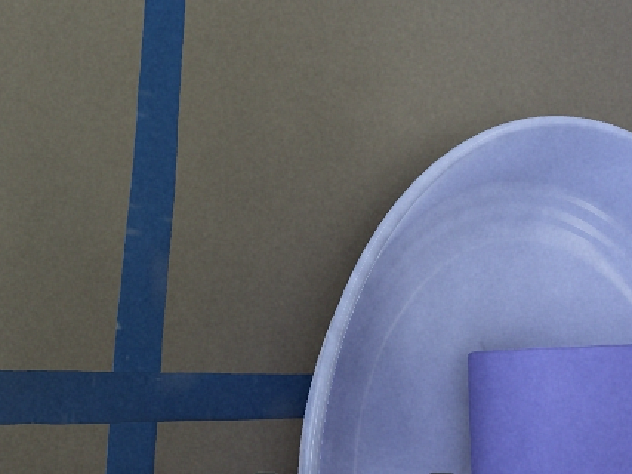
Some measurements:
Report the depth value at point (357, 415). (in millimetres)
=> about 159 millimetres
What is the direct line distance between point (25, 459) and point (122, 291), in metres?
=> about 0.039 metres
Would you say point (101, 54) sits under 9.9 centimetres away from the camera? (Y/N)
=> N
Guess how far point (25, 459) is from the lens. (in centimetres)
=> about 12.5 centimetres
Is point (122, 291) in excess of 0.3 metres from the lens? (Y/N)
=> N
